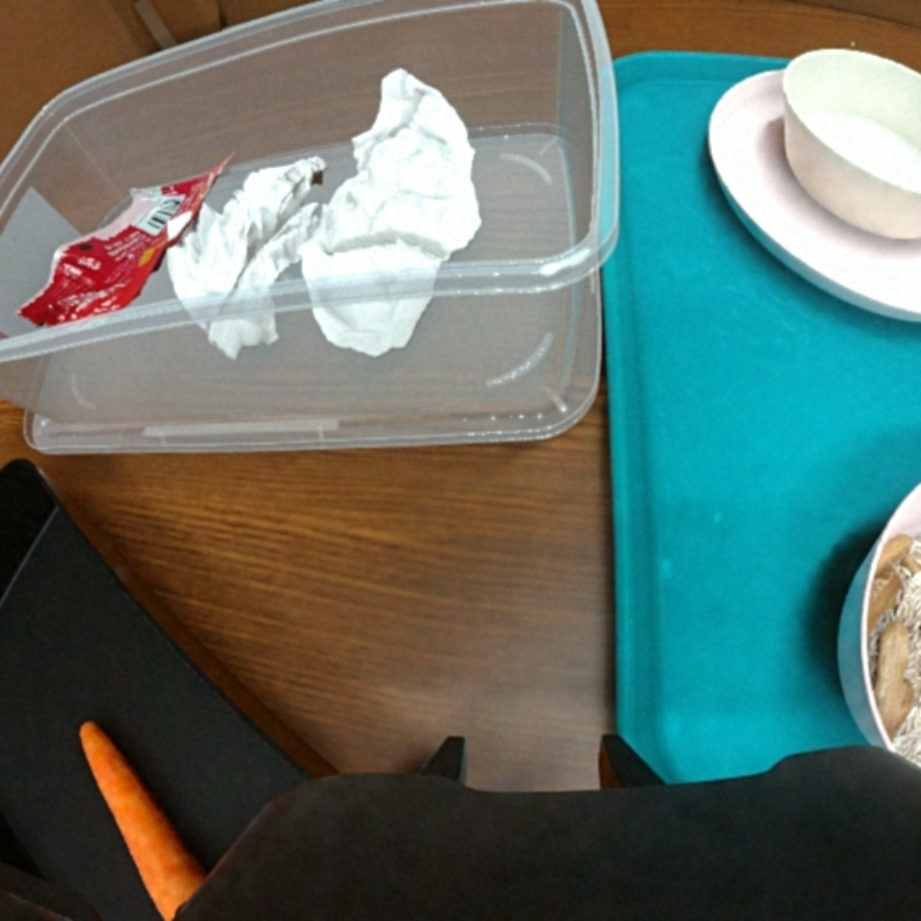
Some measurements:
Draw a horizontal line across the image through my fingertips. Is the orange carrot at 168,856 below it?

Yes

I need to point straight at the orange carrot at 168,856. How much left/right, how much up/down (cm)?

Left: 13.7 cm / down: 9.5 cm

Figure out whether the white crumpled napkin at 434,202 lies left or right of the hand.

Left

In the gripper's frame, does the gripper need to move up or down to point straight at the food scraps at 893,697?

Down

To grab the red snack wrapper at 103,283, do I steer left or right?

Left

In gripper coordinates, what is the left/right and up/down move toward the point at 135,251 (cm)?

Left: 20.7 cm / up: 13.6 cm

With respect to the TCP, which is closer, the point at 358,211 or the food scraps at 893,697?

The food scraps at 893,697

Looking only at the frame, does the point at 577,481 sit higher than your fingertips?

Yes

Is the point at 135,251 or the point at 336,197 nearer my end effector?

The point at 336,197

